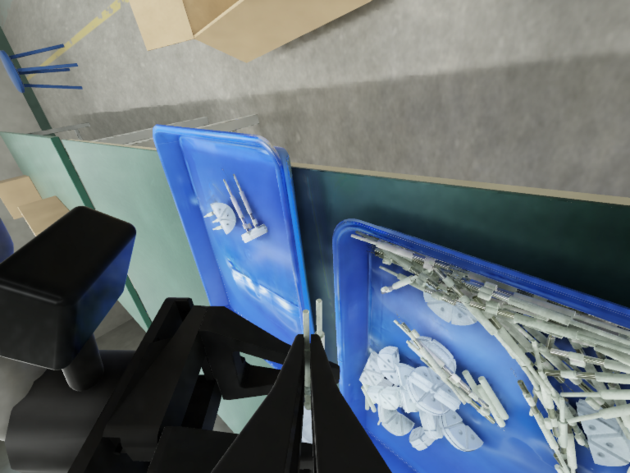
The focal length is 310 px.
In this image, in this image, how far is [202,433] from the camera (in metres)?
0.125

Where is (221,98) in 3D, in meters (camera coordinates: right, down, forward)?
(-0.446, -0.658, 1.500)

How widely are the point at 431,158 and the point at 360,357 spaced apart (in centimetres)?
75.6

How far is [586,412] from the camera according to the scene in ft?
0.590

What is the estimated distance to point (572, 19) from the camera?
609mm

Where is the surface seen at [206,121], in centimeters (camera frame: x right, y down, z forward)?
(-57.5, -60.5, 165.5)

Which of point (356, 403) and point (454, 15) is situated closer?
point (356, 403)

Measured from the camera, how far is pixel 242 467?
0.068m

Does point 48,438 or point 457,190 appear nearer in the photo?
point 48,438

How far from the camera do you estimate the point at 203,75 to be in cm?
152.5

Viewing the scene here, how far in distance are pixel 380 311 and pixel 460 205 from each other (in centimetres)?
12.8

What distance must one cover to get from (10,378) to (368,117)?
101.8 centimetres

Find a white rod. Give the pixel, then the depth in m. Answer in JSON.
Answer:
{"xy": [527, 305], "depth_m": 0.160}

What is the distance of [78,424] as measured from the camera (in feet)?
0.444

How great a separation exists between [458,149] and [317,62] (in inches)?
21.56

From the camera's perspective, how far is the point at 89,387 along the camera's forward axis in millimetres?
142

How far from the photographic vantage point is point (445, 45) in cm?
77.2

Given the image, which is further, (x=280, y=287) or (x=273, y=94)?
(x=273, y=94)
